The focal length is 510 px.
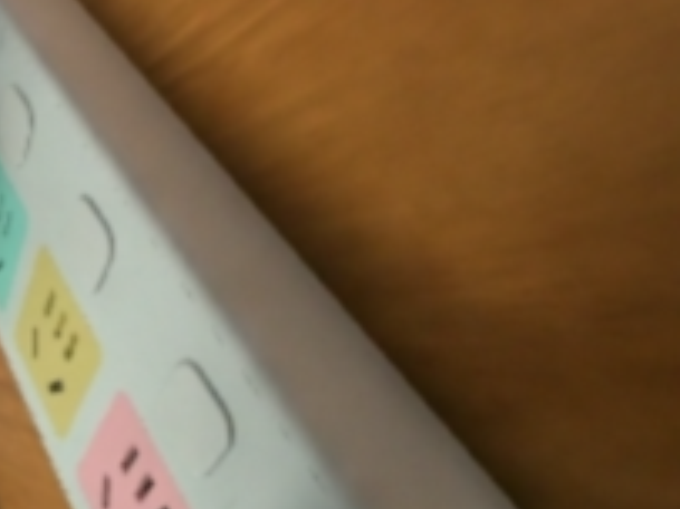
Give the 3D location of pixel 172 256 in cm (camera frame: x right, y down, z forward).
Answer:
(-2.8, 0.1, 7.8)

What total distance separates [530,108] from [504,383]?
1.53 inches

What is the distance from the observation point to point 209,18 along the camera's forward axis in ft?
0.365

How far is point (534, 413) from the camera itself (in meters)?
0.078

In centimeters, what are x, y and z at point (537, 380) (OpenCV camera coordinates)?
(2.6, 1.9, 7.8)

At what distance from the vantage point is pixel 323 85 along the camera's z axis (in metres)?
0.096

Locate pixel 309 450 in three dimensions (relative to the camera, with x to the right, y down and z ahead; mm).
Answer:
(-5, 26, 64)

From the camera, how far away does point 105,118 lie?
96mm

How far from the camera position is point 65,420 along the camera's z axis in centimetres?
10.3

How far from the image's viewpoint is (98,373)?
0.093 metres

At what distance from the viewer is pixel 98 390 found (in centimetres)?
9.3

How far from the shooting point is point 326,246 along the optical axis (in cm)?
9.7

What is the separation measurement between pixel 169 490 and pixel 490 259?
6.5cm

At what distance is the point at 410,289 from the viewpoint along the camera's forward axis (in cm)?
8.8
